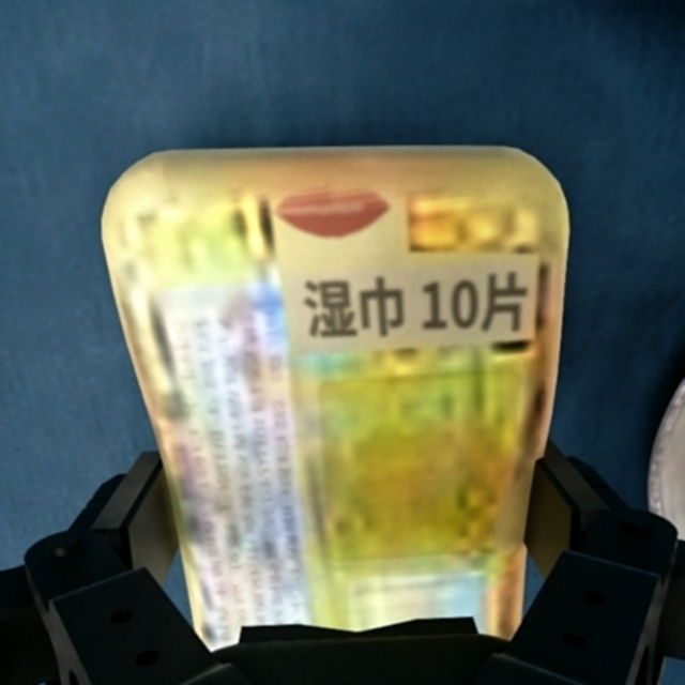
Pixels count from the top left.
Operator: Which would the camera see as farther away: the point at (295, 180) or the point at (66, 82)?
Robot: the point at (66, 82)
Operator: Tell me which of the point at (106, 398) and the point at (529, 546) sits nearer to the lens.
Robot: the point at (529, 546)
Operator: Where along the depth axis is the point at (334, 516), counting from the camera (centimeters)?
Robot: 13.6 centimetres
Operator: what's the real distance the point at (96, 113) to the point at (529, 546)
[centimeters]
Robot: 13.1 centimetres
